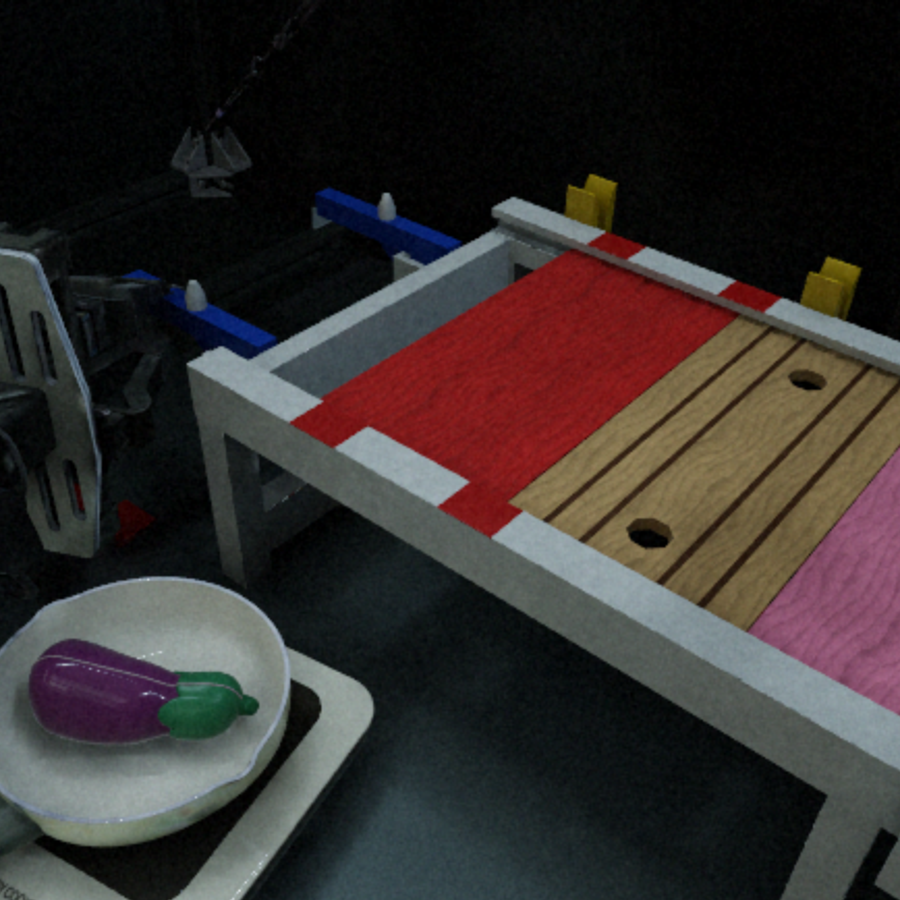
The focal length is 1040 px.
**width check, the toy eggplant vs 1.3 cm: is it wider
(yes/no)**
yes

**how long is the toy eggplant
Measure in centimeters. Digits only.**
7.7

**Of the toy eggplant and the rectangular panel @ 565,382, which lies nearer to the camera?**
toy eggplant

**Let me know the depth of the bracket @ 432,249. Measure in centimeters. Digits only.**
58.6

